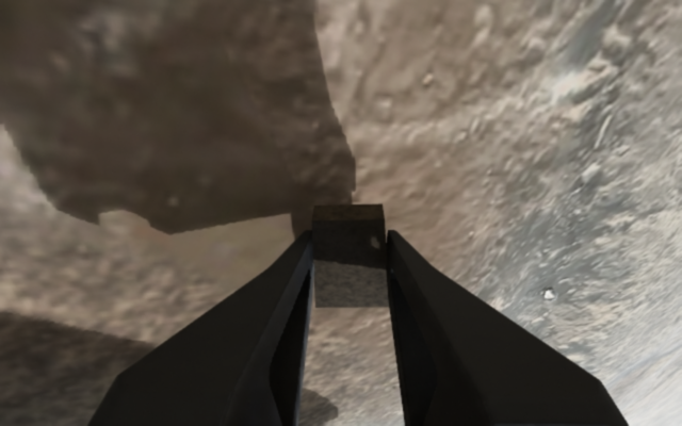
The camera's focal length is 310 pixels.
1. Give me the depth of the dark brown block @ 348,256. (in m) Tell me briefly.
Close to 0.113 meters.
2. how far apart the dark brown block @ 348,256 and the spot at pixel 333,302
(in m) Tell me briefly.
Roughly 0.035 meters.
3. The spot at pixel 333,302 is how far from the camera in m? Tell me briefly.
I'd estimate 0.137 meters.
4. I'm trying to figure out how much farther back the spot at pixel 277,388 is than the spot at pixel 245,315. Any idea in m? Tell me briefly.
It's 0.029 meters deeper.
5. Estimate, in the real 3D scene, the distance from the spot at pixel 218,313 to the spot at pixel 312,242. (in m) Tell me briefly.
Close to 0.050 meters.
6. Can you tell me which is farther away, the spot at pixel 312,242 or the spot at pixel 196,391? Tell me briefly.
The spot at pixel 312,242, I'd say.
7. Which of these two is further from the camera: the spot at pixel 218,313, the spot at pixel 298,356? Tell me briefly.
My answer is the spot at pixel 298,356.
